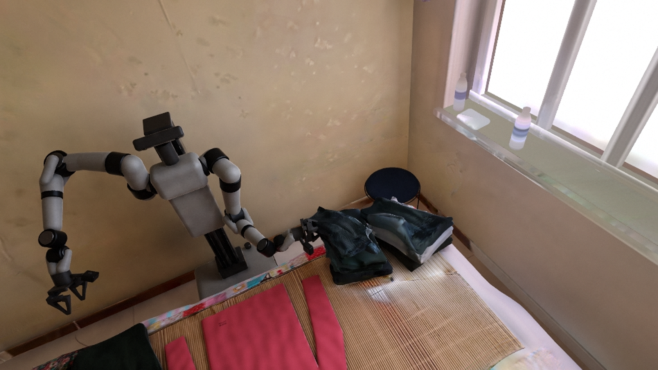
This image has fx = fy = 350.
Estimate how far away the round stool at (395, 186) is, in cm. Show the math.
True span ≈ 34.2 cm
Edges: (365, 181), (420, 190)
Span in the image = sqrt((420 - 365)^2 + (190 - 181)^2) = 56 px
Depth = focal length * true span / span in the image = 350 * 34.2 / 56 = 213.8 cm
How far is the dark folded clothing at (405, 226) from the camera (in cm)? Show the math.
True span ≈ 36.0 cm
Edges: (360, 213), (439, 236)
Span in the image = sqrt((439 - 360)^2 + (236 - 213)^2) = 82 px
Depth = focal length * true span / span in the image = 350 * 36.0 / 82 = 153.7 cm
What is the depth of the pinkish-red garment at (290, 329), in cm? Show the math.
True span ≈ 54.4 cm
Edges: (205, 345), (337, 321)
Span in the image = sqrt((337 - 205)^2 + (345 - 321)^2) = 134 px
Depth = focal length * true span / span in the image = 350 * 54.4 / 134 = 142.1 cm
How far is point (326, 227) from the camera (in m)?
1.40
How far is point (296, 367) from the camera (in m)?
1.31
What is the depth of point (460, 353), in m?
1.28
